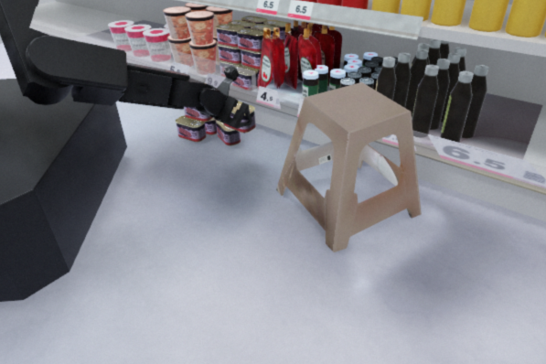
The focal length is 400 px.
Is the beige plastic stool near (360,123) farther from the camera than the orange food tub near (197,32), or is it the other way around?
The orange food tub.
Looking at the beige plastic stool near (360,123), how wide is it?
Around 0.33m.
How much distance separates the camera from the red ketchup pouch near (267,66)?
Around 1.26m.
